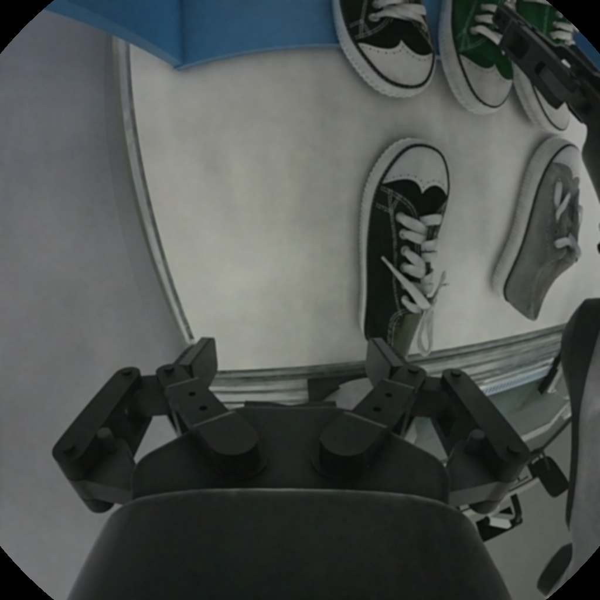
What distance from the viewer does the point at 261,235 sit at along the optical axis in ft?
0.936

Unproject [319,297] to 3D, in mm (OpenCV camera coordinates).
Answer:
(23, -3, 329)

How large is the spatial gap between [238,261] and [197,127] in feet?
0.515

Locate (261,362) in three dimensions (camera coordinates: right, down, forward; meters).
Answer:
(-0.058, 0.093, 0.387)

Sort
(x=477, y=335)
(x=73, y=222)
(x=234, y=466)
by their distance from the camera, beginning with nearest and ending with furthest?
(x=234, y=466), (x=73, y=222), (x=477, y=335)

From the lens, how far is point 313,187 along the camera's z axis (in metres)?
0.258

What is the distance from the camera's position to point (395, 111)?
0.698 ft

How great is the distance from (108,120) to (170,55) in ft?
0.551

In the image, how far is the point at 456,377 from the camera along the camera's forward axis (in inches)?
3.66

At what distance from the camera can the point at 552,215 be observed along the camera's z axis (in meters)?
0.215

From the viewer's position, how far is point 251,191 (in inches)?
10.18

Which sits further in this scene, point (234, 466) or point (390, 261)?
point (390, 261)

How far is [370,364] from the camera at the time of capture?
5.44 inches

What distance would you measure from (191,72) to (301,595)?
32.5cm

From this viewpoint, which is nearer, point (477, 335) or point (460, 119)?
point (460, 119)

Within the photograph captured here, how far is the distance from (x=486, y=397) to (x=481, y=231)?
11.43 inches

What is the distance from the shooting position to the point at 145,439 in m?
0.291

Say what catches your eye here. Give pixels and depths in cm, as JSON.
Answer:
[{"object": "grey shoe", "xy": [557, 163], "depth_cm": 18.9}, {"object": "black shoe", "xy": [411, 204], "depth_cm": 21.8}]
